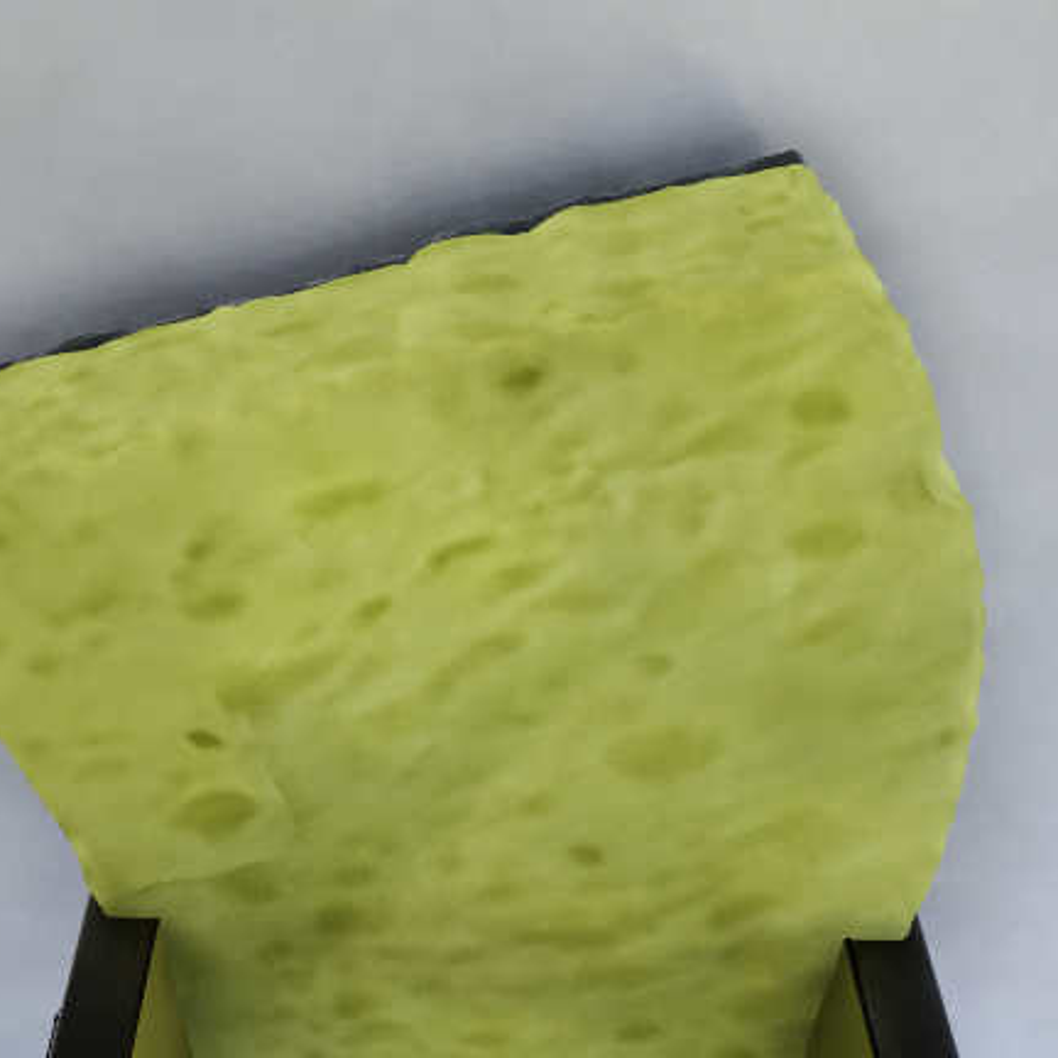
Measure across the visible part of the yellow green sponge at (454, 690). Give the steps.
True size ~ 6.9 cm
Edges: (45, 805), (976, 546)
Size in the image = sqrt((976 - 45)**2 + (805 - 546)**2) = 966 px
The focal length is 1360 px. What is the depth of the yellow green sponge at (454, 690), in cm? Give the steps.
Distance = focal length * true size / size in the image = 1360 * 6.9 / 966 = 9.7 cm
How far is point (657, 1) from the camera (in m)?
0.099
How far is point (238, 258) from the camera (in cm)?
11.1
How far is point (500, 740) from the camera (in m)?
0.097
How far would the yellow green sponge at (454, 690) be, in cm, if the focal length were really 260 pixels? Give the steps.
Distance = focal length * true size / size in the image = 260 * 6.9 / 966 = 1.9 cm
